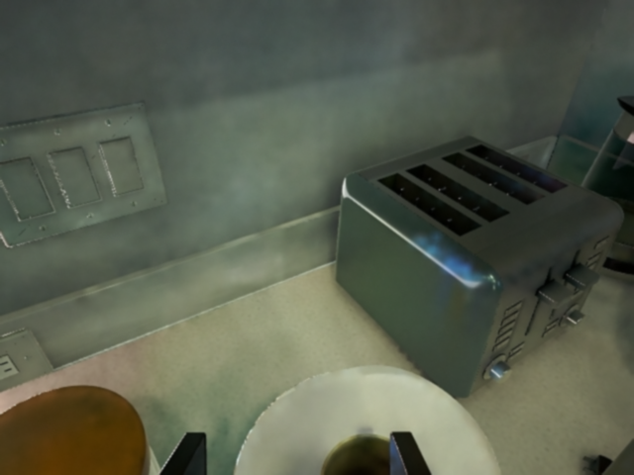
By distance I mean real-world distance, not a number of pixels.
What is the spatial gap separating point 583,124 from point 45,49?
2.927 ft

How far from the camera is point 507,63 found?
0.69 m

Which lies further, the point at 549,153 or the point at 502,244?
the point at 549,153

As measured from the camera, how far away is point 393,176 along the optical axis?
555mm

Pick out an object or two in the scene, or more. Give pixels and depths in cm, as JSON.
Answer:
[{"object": "steel toaster", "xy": [444, 223], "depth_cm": 51.3}]

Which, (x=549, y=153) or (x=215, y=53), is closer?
(x=215, y=53)

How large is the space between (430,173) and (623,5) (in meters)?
0.50

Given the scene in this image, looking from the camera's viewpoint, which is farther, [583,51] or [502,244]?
[583,51]

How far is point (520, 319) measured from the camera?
1.552ft

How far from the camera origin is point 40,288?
49.2 centimetres

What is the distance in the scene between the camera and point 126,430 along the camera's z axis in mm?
271

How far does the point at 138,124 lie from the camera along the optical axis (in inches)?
17.58

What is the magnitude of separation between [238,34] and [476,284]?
13.96 inches

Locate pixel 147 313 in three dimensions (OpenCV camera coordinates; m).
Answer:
(-0.227, 0.101, 0.575)

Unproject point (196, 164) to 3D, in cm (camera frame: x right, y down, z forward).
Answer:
(-14.3, -8.6, 50.9)

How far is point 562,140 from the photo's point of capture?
0.87 metres

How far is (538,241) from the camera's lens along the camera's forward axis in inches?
17.44

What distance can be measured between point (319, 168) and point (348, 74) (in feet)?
0.43
